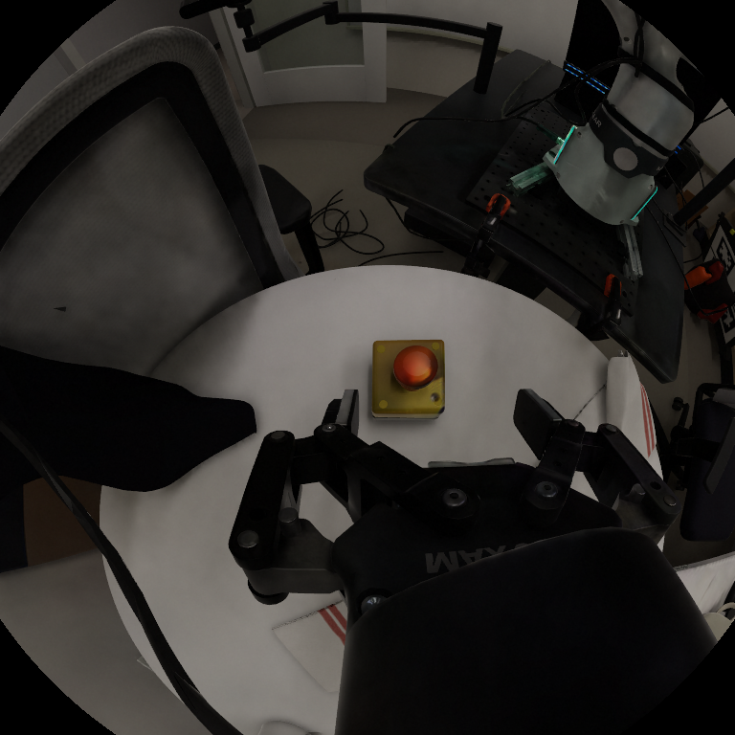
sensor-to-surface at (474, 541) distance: 6.4 cm
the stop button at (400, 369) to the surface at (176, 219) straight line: 23.5 cm
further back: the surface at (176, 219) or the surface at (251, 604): the surface at (251, 604)
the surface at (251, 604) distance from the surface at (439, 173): 66.0 cm
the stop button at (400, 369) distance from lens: 26.3 cm
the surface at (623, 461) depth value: 8.1 cm
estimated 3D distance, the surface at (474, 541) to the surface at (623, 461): 7.0 cm
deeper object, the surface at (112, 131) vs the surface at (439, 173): the surface at (439, 173)
